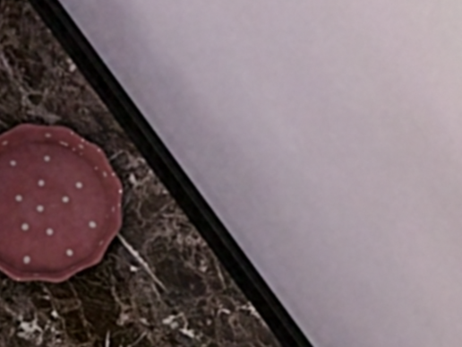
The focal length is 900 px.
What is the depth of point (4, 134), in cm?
109.4
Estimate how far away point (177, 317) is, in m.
1.133
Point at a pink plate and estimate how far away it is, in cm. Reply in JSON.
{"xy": [15, 199], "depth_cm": 110.4}
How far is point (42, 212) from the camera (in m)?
1.110
